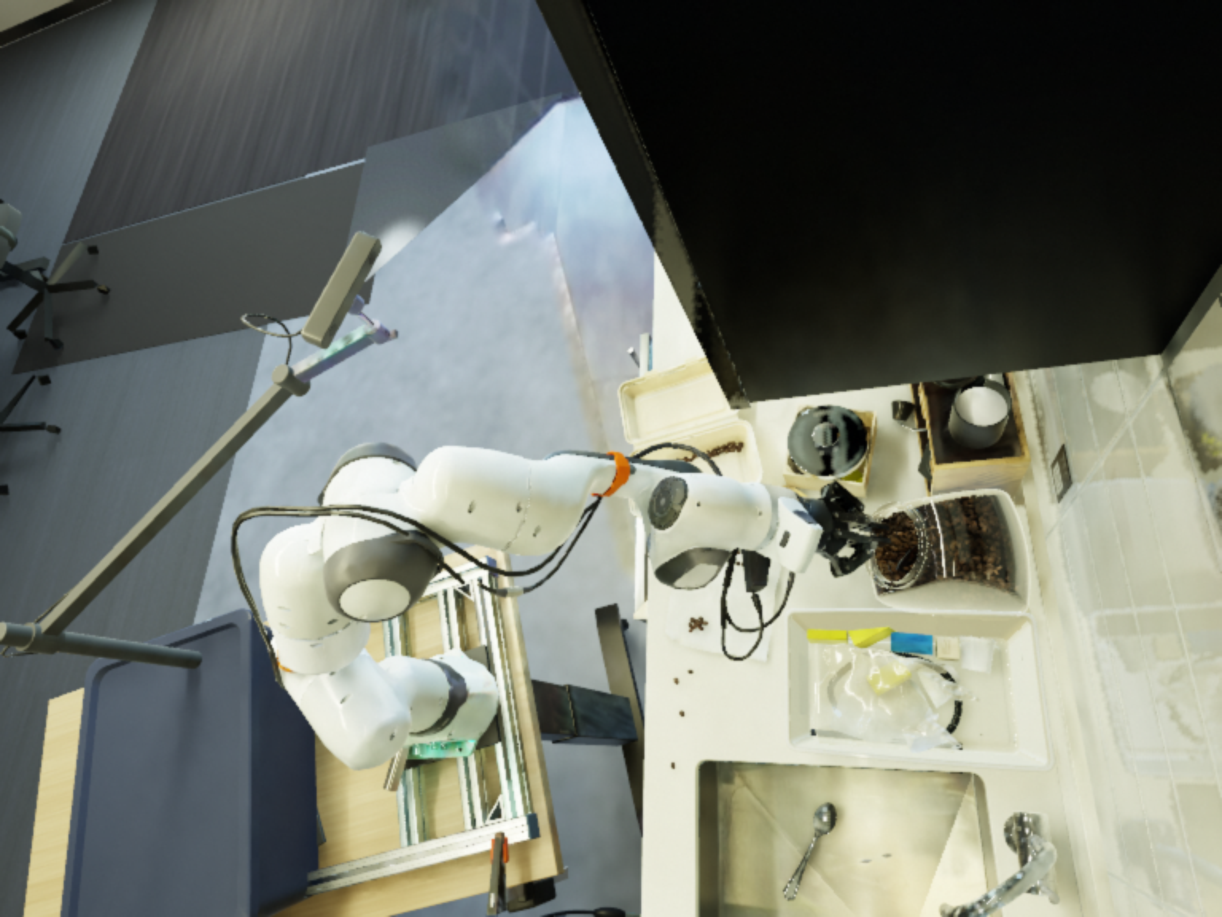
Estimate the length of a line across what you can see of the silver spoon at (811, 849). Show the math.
Actual size: about 16.5 cm
Edge pixels: (791, 900), (831, 804)
Apparent size = sqrt((831 - 791)^2 + (900 - 804)^2) = 104 px
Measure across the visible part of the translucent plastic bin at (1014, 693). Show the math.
Actual size: about 20.1 cm
Edge pixels: (917, 764), (921, 610)
Apparent size = sqrt((921 - 917)^2 + (764 - 610)^2) = 154 px
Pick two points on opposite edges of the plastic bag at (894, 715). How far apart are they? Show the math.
Actual size: about 12.6 cm
Edge pixels: (889, 748), (904, 657)
Apparent size = sqrt((904 - 889)^2 + (748 - 657)^2) = 92 px
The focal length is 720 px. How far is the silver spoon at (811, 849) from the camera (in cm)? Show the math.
Depth = focal length * actual size / apparent size = 720 * 16.5 / 104 = 114.2 cm
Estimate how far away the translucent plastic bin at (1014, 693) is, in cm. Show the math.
Depth = focal length * actual size / apparent size = 720 * 20.1 / 154 = 94.0 cm
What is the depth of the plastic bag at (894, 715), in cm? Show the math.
Depth = focal length * actual size / apparent size = 720 * 12.6 / 92 = 98.6 cm
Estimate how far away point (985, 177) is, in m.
0.394
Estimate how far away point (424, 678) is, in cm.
110.3
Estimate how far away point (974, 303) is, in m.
0.503
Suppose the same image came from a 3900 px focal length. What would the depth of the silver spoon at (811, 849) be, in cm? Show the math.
Depth = focal length * actual size / apparent size = 3900 * 16.5 / 104 = 618.8 cm
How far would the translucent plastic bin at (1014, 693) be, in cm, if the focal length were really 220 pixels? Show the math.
Depth = focal length * actual size / apparent size = 220 * 20.1 / 154 = 28.7 cm
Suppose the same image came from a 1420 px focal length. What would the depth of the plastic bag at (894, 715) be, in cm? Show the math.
Depth = focal length * actual size / apparent size = 1420 * 12.6 / 92 = 194.5 cm
